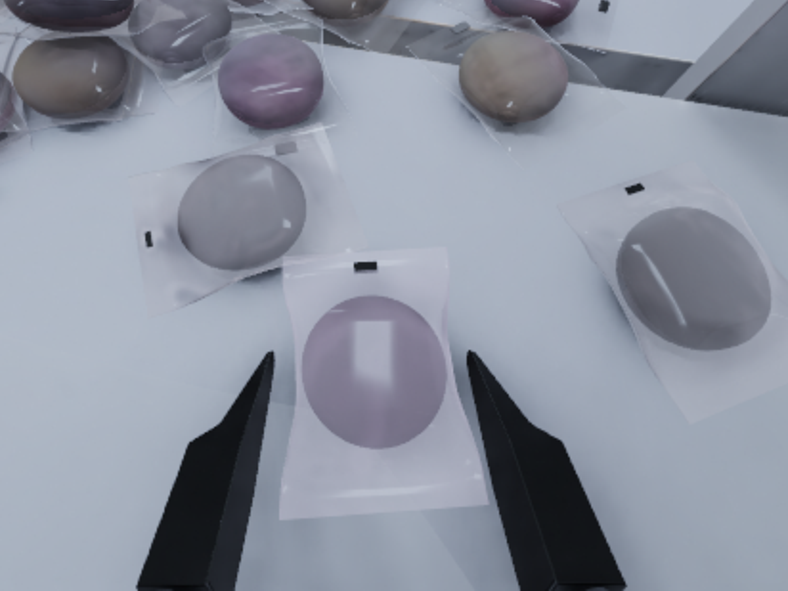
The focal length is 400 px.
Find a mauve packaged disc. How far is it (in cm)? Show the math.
Location: (398, 373)
Edges: (365, 250), (384, 512)
Size in pixels = √((384 − 365)² + (512 − 250)²) = 263 px
Real size ≈ 7.9 cm
Depth = focal length × real size ÷ size in pixels = 400 × 7.9 ÷ 263 = 12.0 cm
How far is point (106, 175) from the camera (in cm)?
16.9
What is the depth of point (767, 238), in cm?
15.7
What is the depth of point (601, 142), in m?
0.174
